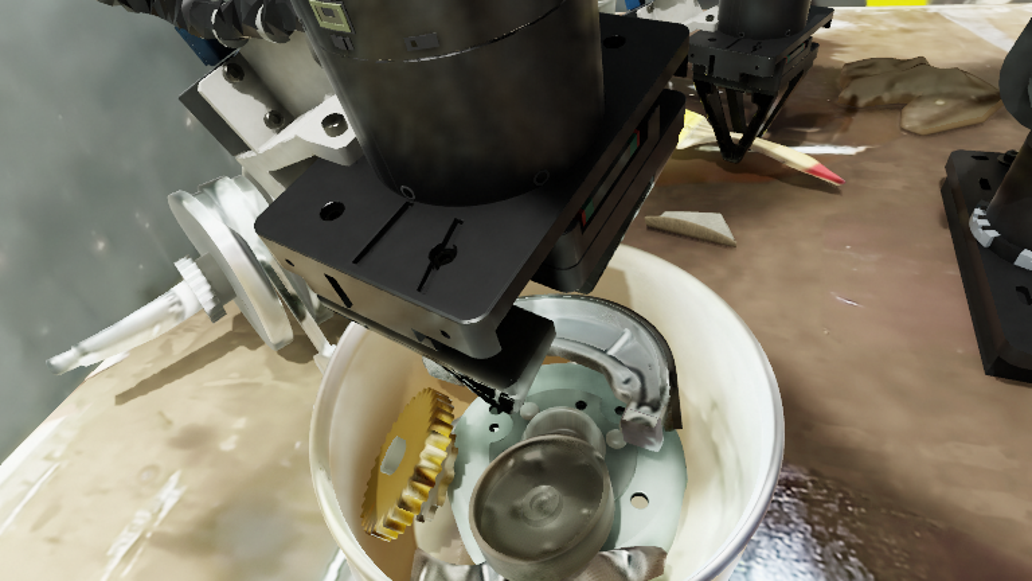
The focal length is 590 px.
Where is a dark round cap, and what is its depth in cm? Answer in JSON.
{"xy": [512, 522], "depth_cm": 21.5}
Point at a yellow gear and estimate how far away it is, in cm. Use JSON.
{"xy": [429, 447], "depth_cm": 22.9}
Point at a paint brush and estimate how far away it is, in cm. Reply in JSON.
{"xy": [770, 148], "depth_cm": 44.1}
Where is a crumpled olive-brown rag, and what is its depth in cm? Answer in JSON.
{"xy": [938, 90], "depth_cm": 50.9}
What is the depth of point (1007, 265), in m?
0.33
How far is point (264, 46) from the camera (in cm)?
16.1
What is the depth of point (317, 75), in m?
0.16
